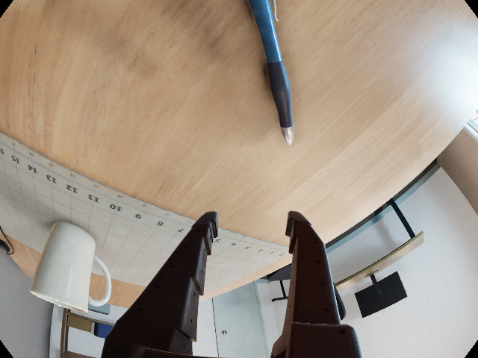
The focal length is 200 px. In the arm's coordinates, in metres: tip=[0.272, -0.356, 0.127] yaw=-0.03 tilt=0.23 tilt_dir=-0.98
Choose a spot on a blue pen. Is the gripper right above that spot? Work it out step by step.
Blue pen: pixel (267, 28)
Spot straight below the gripper: (230, 142)
Offset right in the picture: about 0.019 m
Offset up in the picture: about 0.080 m
Picture right, in the arm's axes = (cos(yaw), sin(yaw)) = (cos(-0.03), sin(-0.03)) = (1.000, -0.030)
Picture up, in the arm's axes = (-sin(yaw), cos(yaw)) = (0.030, 1.000)
Move = offset right * picture right + offset up * picture up = 0.019 * (1.000, -0.030) + 0.080 * (0.030, 1.000) = (0.021, 0.079) m
New position = tip + move = (0.272, -0.356) + (0.021, 0.079) = (0.293, -0.277) m
Length of the move = sqrt(0.021^2 + 0.079^2) = 0.082 m
Lined up (within 0.02 m)? 0.082 >= 0.02, so no
